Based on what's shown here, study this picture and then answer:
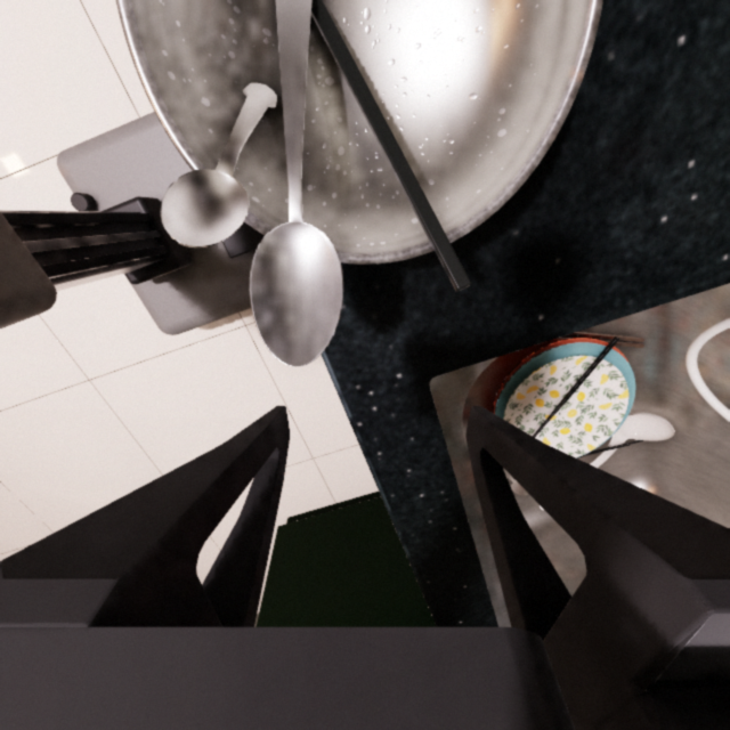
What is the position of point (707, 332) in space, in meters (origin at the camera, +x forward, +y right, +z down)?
(0.399, 0.408, -0.039)

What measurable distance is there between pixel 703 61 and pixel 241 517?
338 mm

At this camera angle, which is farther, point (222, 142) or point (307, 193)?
point (307, 193)

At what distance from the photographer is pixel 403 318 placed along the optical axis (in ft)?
0.824

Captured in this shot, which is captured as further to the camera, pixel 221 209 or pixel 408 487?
pixel 408 487

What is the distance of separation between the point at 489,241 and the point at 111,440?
1.546 m

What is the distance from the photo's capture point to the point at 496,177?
16.5 centimetres

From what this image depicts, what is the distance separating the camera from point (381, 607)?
100.8cm

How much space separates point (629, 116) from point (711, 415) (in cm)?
48.3

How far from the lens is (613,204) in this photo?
22.6 cm

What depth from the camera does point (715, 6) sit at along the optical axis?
0.612 feet

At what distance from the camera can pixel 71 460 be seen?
1.316 meters

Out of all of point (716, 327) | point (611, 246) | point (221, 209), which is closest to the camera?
point (221, 209)

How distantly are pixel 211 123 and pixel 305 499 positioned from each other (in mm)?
1489

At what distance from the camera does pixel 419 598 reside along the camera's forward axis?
3.268ft

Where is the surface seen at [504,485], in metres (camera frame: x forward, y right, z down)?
(0.101, 0.042, 0.036)

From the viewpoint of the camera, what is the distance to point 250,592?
8.5 cm
